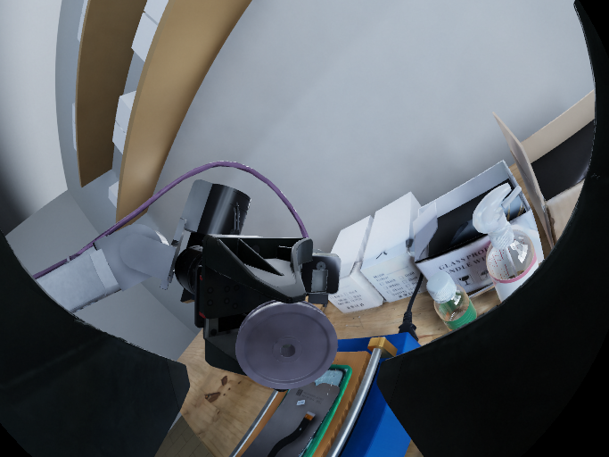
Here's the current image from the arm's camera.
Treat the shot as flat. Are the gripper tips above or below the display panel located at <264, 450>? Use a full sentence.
The gripper tips appear above the display panel located at <264, 450> in the shot.
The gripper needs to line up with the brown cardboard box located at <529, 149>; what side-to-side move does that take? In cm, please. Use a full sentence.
Centering the tool tip on the brown cardboard box located at <529, 149> calls for a sideways translation of 37.7 cm right.
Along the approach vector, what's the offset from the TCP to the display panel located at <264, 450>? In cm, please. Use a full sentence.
Along the tool axis, the display panel located at <264, 450> sits beyond the tool tip by 9.5 cm.
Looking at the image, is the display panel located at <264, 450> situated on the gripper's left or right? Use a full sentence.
Relative to the end effector, the display panel located at <264, 450> falls on the left.
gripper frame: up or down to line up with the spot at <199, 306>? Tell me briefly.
Shift down.
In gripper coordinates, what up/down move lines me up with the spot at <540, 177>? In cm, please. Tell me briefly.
You'd move 9.0 cm up.
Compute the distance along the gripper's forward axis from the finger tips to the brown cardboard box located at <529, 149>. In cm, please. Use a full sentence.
The axial distance from the jaws to the brown cardboard box located at <529, 149> is 14.9 cm.
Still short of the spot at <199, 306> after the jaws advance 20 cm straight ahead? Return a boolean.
False
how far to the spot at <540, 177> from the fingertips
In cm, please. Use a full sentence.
The spot at <540, 177> is located 39.9 cm from the end effector's fingertips.
